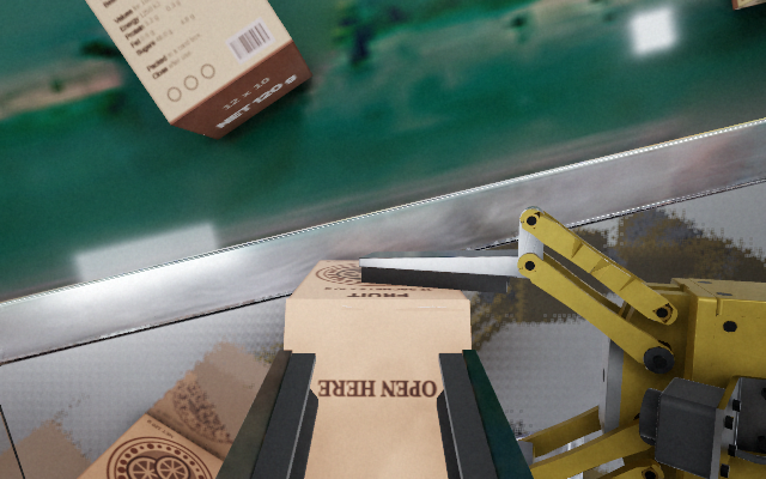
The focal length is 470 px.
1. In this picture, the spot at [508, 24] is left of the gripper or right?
right
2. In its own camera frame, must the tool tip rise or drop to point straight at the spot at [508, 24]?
up
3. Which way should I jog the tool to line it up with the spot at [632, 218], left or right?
right
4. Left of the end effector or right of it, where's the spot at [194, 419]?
left
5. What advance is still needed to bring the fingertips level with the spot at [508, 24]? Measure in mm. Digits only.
196
